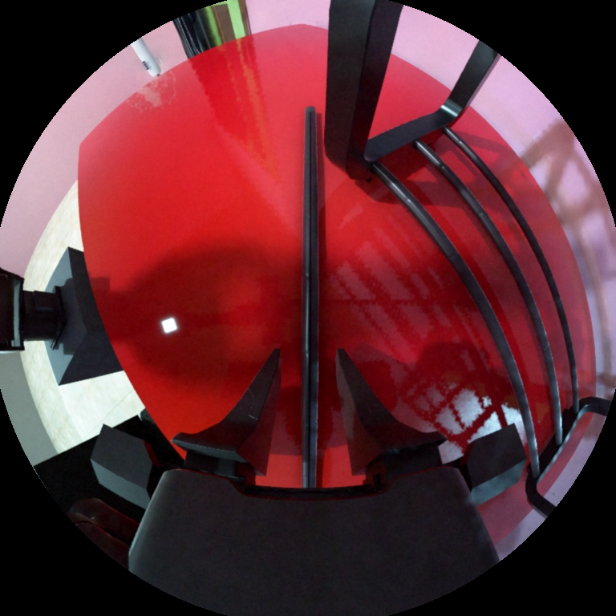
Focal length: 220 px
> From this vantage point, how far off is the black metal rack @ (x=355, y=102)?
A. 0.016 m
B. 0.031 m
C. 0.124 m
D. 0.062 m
D.
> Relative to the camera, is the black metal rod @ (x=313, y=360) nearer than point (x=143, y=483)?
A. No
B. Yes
A.
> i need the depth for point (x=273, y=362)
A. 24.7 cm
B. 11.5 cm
B.
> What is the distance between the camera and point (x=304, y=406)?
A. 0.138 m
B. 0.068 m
A.
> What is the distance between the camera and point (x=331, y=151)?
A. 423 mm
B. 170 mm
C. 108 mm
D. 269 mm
C.
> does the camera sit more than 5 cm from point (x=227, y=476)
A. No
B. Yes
B.
